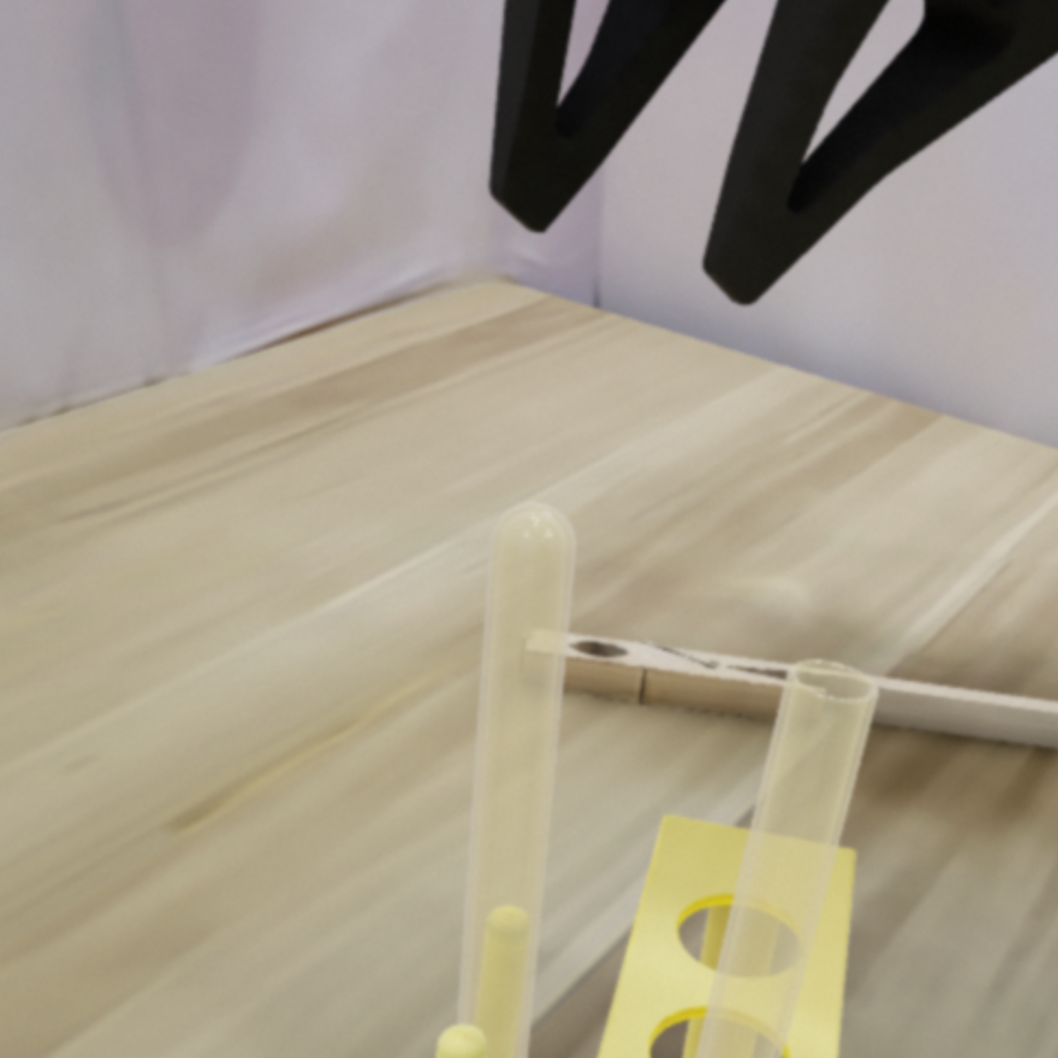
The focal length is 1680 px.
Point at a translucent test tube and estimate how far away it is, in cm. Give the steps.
Location: (526, 677)
Opposite edges: (468, 858), (545, 863)
Span in the image = sqrt((545 - 468)**2 + (863 - 858)**2) = 77 px
Physical span ~ 1.3 cm
Depth = focal length * physical span / span in the image = 1680 * 1.3 / 77 = 28.4 cm
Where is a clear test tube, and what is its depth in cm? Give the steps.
Location: (774, 883)
Opposite edges: (738, 874), (823, 896)
Span in the image = sqrt((823 - 738)**2 + (896 - 874)**2) = 88 px
Physical span ~ 1.4 cm
Depth = focal length * physical span / span in the image = 1680 * 1.4 / 88 = 26.7 cm
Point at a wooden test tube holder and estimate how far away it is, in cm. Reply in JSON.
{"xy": [741, 680], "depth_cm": 53.4}
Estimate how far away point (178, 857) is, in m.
0.434
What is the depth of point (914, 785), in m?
0.520
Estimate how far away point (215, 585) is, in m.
0.564
